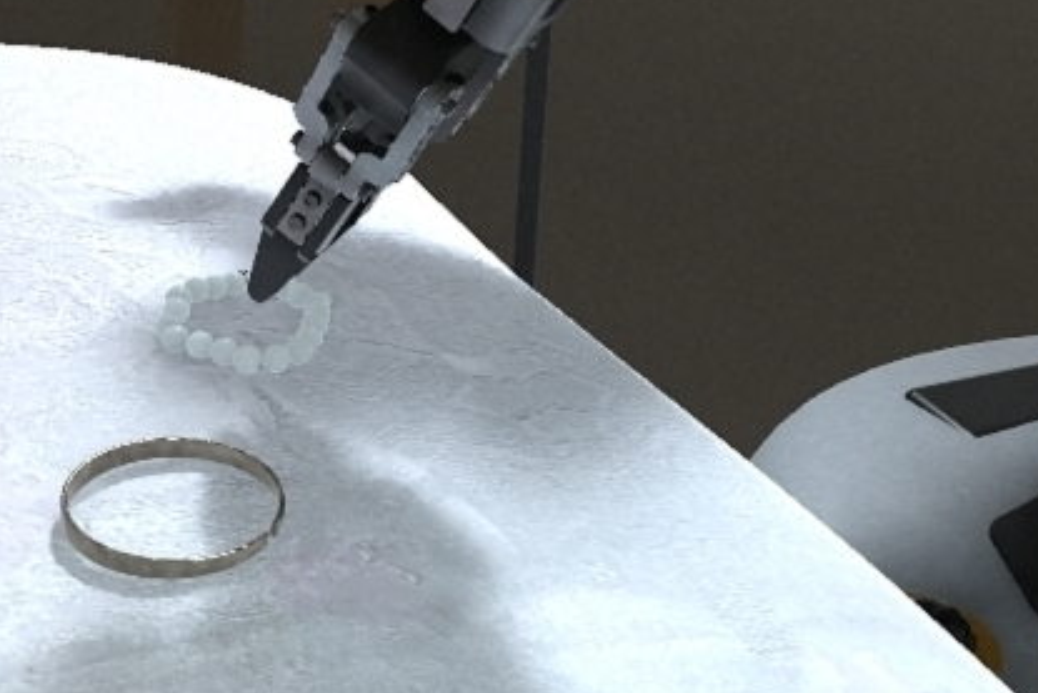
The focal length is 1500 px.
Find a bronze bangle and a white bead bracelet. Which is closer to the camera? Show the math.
Bronze bangle: pixel (103, 464), depth ~ 45.6 cm
White bead bracelet: pixel (178, 336), depth ~ 52.7 cm
Depths: 45.6 < 52.7
Closer: bronze bangle
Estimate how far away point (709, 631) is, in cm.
42.8
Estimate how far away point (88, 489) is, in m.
0.452
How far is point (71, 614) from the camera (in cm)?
39.9
